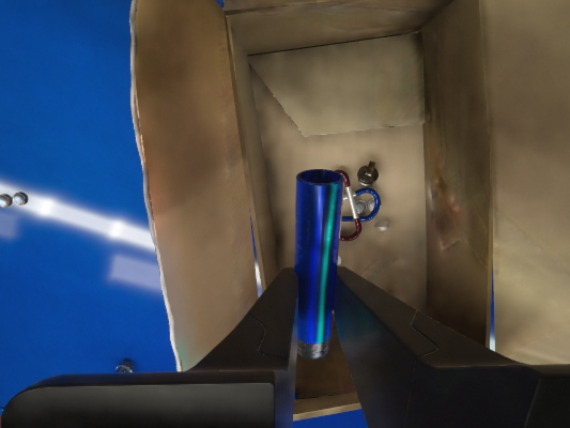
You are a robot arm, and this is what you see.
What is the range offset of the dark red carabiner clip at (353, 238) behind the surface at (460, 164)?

40 millimetres.

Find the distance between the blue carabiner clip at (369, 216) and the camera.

212 millimetres.

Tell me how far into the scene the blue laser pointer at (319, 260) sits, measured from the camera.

92 millimetres.

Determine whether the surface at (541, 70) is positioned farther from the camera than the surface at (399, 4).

No.

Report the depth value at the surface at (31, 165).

213 millimetres.

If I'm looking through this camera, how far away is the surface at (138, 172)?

215 millimetres.

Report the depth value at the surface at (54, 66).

199 millimetres.

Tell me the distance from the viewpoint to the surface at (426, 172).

211 millimetres.

